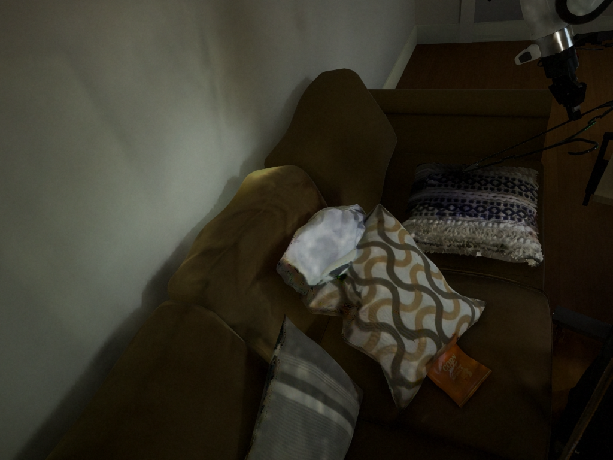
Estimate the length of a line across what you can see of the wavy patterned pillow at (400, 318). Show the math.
True span ≈ 37.9 cm
Edges: (337, 259), (440, 355)
Span in the image = √((440 − 337)² + (355 − 259)²) = 141 px
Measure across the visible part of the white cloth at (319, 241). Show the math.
True span ≈ 13.7 cm
Edges: (304, 225), (337, 259)
Span in the image = √((337 − 304)² + (259 − 225)²) = 47 px
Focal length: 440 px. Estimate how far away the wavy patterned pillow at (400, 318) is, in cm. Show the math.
Distance from the camera = focal length × true span / span in the image = 440 × 37.9 / 141 = 118.3 cm
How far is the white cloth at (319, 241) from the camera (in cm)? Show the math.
Distance from the camera = focal length × true span / span in the image = 440 × 13.7 / 47 = 128.3 cm
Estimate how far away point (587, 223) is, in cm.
212.2
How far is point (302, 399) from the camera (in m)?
1.029
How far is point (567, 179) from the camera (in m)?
2.367
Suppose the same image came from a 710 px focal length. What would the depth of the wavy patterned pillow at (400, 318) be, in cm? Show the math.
Distance from the camera = focal length × true span / span in the image = 710 × 37.9 / 141 = 190.8 cm
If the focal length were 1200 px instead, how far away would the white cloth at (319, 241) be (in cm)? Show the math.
Distance from the camera = focal length × true span / span in the image = 1200 × 13.7 / 47 = 349.8 cm
